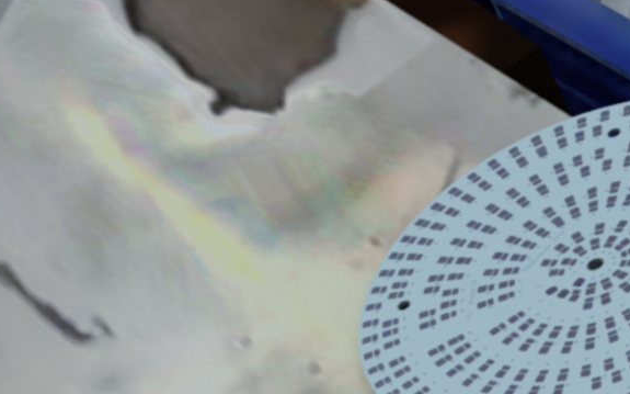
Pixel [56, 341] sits 45.2 inches from the camera.
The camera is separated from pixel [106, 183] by 47.1 inches.
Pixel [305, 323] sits 43.8 inches from the camera.
